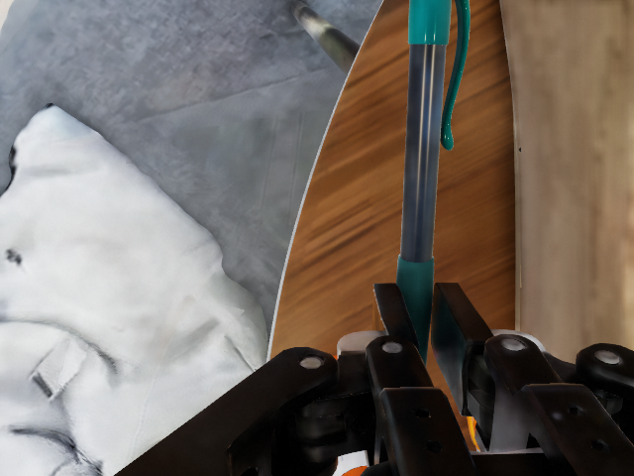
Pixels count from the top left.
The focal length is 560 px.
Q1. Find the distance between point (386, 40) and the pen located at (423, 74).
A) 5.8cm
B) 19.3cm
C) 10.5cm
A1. C

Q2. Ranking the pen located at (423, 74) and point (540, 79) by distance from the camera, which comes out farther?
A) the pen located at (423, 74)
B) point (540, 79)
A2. B

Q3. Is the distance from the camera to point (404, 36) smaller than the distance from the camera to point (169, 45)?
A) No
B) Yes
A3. B

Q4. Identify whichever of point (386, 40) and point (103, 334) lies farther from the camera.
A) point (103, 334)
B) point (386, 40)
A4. A

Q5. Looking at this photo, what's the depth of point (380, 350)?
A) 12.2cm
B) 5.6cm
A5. A

